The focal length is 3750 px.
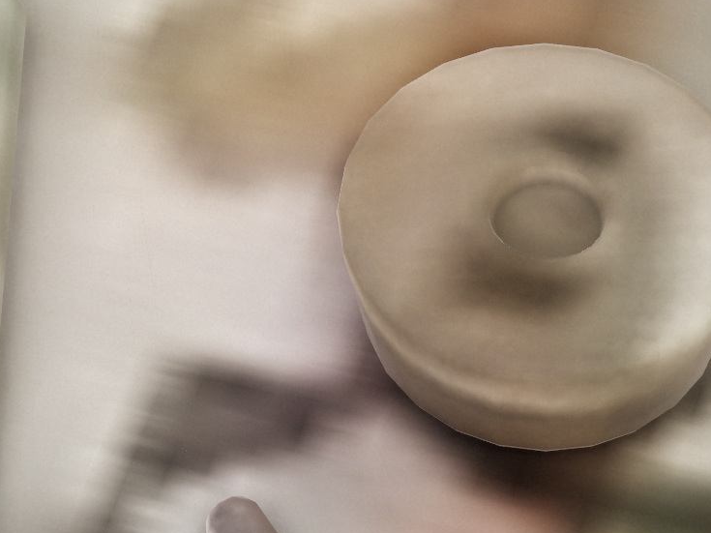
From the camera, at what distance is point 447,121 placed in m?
0.569

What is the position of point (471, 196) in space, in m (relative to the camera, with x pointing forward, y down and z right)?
(0.560, -0.010, 0.017)

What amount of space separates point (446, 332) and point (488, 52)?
54mm

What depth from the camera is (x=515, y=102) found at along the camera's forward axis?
57.1 centimetres

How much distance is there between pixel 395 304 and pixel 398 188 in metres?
0.021

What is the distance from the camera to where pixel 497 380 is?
1.784ft

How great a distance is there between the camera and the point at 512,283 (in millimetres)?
550

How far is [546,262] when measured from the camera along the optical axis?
553 millimetres

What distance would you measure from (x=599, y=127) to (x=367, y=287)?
0.151ft

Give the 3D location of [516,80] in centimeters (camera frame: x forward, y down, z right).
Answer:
(57.3, -2.8, 2.5)

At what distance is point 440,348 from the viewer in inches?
21.43

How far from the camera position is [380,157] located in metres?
0.564

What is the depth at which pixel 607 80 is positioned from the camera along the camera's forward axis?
57.3 cm

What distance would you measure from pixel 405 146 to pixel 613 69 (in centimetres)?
3.5

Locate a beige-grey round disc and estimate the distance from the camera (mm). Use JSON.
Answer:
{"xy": [615, 268], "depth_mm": 552}
